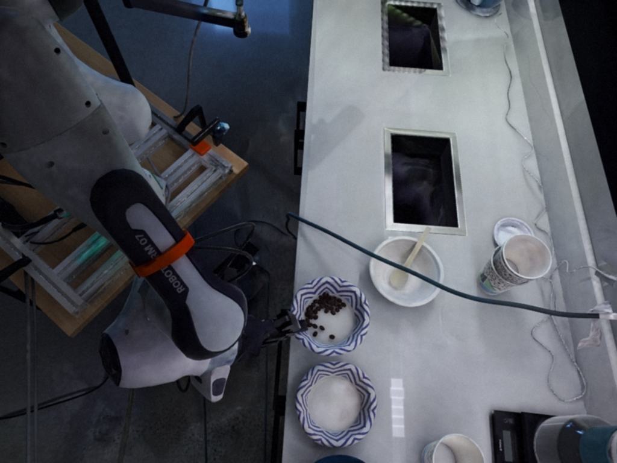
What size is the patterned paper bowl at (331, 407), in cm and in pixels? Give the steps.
Real span ≈ 15.2 cm
Edge pixels: (295, 404), (377, 404)
Apparent span = 377 - 295 = 82 px
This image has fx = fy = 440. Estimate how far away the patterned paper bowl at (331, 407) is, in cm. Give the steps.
Depth = focal length × real span / apparent span = 440 × 15.2 / 82 = 81.6 cm
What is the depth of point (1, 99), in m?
0.38
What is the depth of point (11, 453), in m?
1.54
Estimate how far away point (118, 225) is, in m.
0.43
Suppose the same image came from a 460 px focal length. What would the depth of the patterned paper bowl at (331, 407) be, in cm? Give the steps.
Depth = focal length × real span / apparent span = 460 × 15.2 / 82 = 85.3 cm
